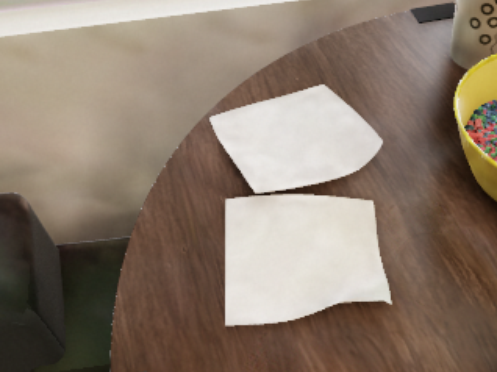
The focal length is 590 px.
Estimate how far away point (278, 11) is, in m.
1.061
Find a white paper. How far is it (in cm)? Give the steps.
Pixel: (332, 235)
Edges: (225, 260), (381, 260)
Size in the image = 381 - 225 = 156 px
Real size ~ 12.2 cm
Depth = focal length * real size / size in the image = 590 * 12.2 / 156 = 46.1 cm
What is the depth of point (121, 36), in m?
1.052
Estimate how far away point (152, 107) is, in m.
1.186
